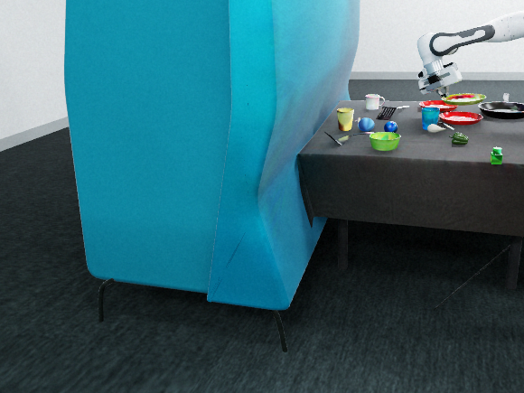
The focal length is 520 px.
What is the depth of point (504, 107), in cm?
247.9
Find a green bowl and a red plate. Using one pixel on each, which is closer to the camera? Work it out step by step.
Green bowl: pixel (380, 138), depth ≈ 205.4 cm
Red plate: pixel (472, 116), depth ≈ 236.7 cm
Depths: 205.4 < 236.7
Closer: green bowl
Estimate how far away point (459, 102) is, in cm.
222.9
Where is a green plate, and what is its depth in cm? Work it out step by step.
Pixel: (469, 97)
Edges: (442, 101), (485, 98)
Size in the image = √((485 - 442)² + (101 - 98)²) = 43 px
Real size ≈ 19.0 cm
Distance = focal length · real size / size in the image = 520 · 19.0 / 43 = 229.8 cm
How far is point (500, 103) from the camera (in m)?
2.49
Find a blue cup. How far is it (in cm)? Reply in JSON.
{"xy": [430, 114], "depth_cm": 218.8}
